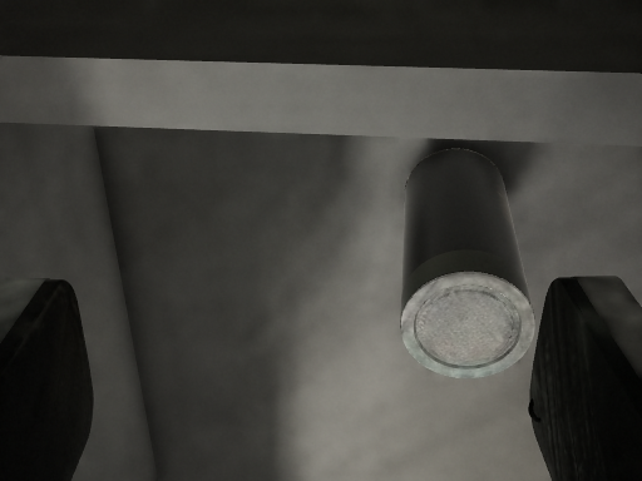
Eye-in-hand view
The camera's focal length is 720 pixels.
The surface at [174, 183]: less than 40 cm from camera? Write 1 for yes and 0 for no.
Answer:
1
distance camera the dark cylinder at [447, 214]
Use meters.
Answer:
0.240 m
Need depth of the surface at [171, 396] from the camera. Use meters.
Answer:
0.376 m
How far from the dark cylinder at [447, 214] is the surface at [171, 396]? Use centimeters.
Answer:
20.2 cm
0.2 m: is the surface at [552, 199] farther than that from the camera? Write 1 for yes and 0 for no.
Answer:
1
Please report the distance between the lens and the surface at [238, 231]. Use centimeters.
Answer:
31.8 cm
